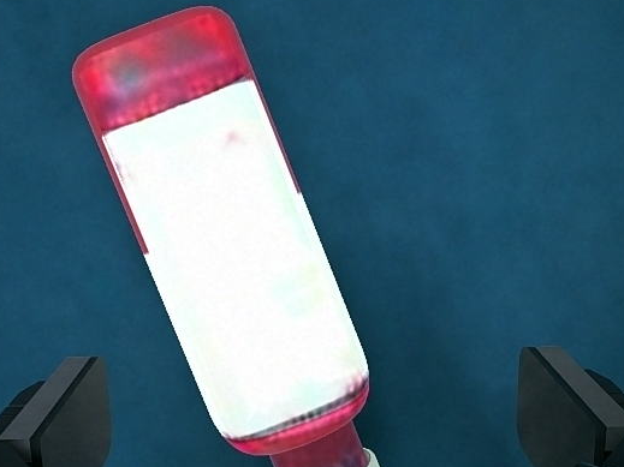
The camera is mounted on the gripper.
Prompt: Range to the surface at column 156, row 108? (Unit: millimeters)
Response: I'd say 222 mm.

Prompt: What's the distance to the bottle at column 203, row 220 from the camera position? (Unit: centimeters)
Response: Roughly 22.5 cm.

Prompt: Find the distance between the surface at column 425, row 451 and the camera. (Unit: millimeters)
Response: The camera is 289 mm from the surface at column 425, row 451.

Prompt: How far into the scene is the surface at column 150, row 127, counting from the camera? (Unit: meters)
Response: Roughly 0.222 m.

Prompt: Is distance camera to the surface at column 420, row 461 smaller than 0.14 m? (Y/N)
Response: N.

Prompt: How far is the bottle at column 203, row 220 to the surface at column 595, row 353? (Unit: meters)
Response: roughly 0.170 m

